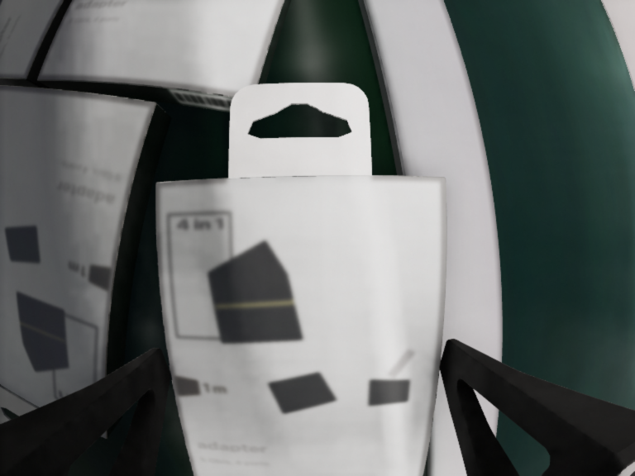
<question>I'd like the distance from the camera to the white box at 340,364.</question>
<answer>10 centimetres</answer>
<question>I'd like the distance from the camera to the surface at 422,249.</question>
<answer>10 centimetres</answer>
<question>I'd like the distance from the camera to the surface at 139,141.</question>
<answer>10 centimetres</answer>
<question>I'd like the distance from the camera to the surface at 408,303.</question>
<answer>10 centimetres</answer>
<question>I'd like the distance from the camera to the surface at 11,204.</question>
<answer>9 centimetres</answer>
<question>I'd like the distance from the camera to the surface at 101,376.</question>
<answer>10 centimetres</answer>
